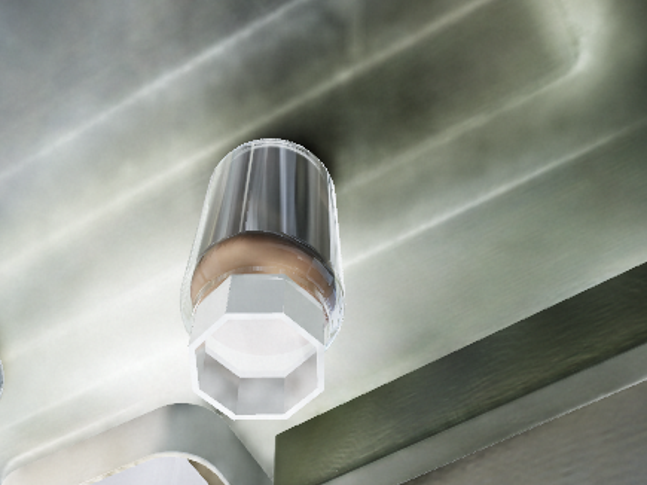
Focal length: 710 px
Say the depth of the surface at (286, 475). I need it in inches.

About 10.2in.

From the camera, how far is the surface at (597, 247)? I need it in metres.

Close to 0.245m.

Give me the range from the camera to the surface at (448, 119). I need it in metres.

Around 0.221m.

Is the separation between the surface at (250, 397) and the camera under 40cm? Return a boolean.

true

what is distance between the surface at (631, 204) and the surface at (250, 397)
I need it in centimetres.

Around 14.7cm.

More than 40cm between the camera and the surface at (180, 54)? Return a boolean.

false

